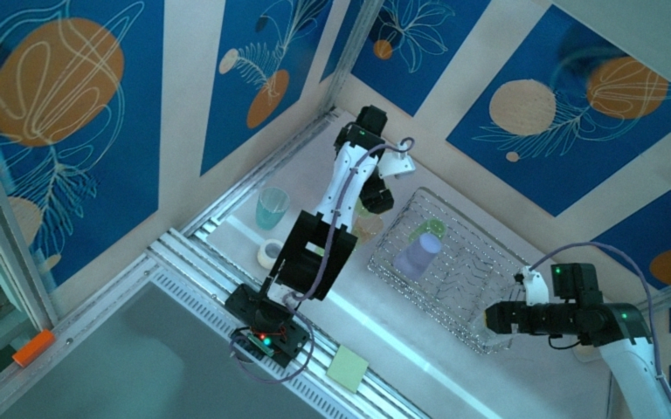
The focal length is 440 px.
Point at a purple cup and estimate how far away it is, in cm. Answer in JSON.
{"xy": [426, 247], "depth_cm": 106.6}
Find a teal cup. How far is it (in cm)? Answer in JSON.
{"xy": [263, 219], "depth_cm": 107.4}
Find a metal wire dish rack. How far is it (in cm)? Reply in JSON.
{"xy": [426, 293], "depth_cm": 104.8}
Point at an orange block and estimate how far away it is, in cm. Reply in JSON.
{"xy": [41, 340], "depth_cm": 79.4}
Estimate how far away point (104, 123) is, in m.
0.60
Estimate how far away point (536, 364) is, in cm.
118.1
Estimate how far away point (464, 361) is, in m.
1.11
